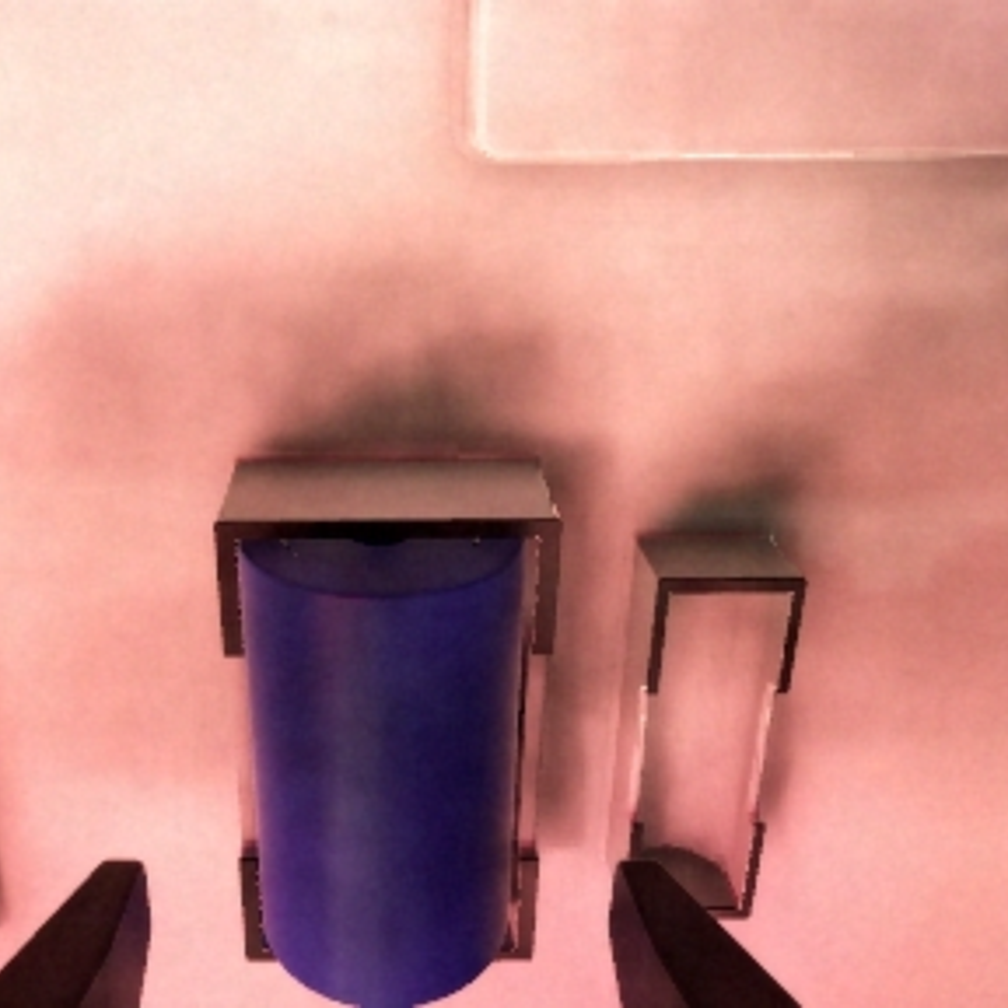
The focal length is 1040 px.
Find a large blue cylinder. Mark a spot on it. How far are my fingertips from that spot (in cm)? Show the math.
Where the fingertips would meet: at (379, 896), depth ~ 11.0 cm
Large blue cylinder: at (369, 712), depth ~ 11.0 cm
Forward = object depth - fingertip depth = 11.0 - 11.0 = 0.0 cm
Right of the fingertips ~ -0.1 cm
Down from the fingertips ~ -1.9 cm
Distance = sqrt(forward**2 + right**2 + down**2) = sqrt(0.0**2 + (-0.1)**2 + (-1.9)**2) = 1.9 cm
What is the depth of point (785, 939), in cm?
16.6
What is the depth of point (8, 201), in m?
0.12
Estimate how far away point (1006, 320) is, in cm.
12.7
